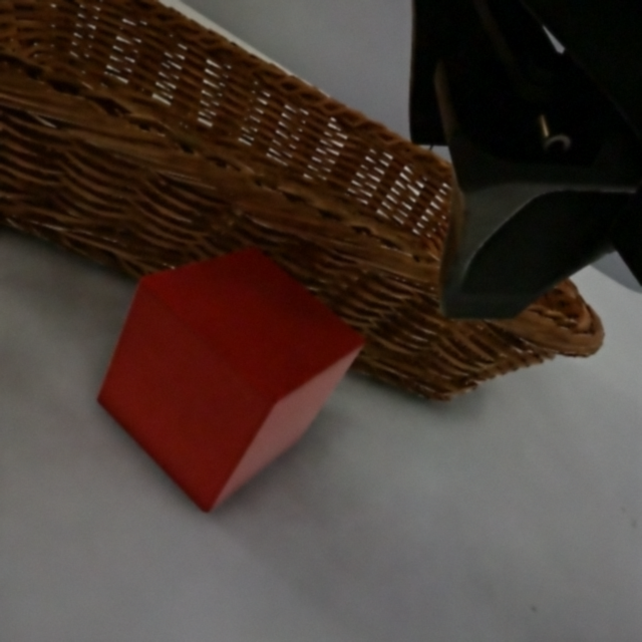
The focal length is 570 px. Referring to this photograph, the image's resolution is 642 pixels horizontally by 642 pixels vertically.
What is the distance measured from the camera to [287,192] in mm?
182

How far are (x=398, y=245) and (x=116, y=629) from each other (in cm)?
13.7

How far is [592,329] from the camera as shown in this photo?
221mm

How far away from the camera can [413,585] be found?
0.174m

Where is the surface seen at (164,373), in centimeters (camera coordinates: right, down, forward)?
(-4.2, 1.4, 15.1)

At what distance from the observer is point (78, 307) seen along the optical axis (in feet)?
0.650

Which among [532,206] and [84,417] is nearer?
[532,206]

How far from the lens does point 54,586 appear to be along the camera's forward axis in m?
0.128

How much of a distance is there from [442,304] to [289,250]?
7.0 centimetres

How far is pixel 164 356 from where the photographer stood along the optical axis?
5.86 inches

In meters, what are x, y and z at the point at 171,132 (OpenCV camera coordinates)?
(-0.046, -0.057, 0.172)

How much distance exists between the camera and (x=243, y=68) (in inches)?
12.48

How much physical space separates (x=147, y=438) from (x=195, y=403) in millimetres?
25

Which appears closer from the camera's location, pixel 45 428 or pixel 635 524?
pixel 45 428

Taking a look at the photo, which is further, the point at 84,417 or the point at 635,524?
the point at 635,524

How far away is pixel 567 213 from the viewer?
0.385ft
